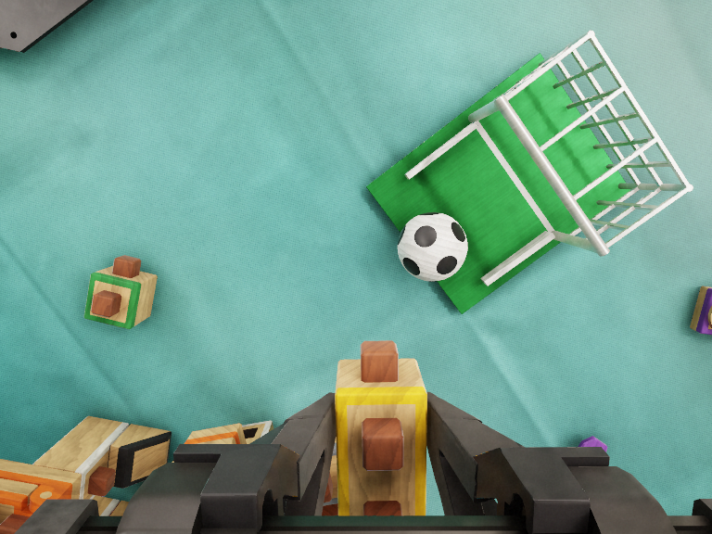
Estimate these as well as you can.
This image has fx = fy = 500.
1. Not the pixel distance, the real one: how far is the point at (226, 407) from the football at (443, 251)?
20.0 centimetres
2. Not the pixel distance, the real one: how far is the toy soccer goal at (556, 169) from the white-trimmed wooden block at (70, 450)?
37.1 centimetres
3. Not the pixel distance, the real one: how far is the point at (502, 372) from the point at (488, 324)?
3.7 centimetres
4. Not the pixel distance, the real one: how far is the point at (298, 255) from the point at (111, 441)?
18.3 centimetres
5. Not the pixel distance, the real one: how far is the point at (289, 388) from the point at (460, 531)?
27.2 centimetres
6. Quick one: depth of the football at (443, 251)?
29.3 centimetres
